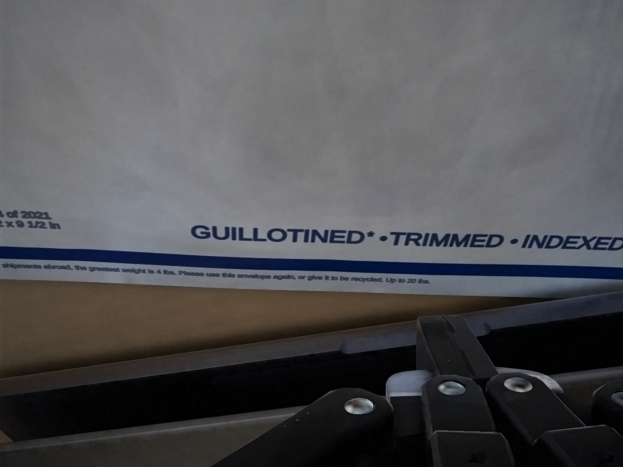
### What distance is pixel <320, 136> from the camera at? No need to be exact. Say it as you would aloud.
Eighteen centimetres

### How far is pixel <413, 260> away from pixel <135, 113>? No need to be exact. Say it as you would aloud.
Ten centimetres

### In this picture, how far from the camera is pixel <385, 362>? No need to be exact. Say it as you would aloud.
Twenty-four centimetres

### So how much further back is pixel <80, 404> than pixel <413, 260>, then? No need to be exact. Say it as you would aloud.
Four centimetres

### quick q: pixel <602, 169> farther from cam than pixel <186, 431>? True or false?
False

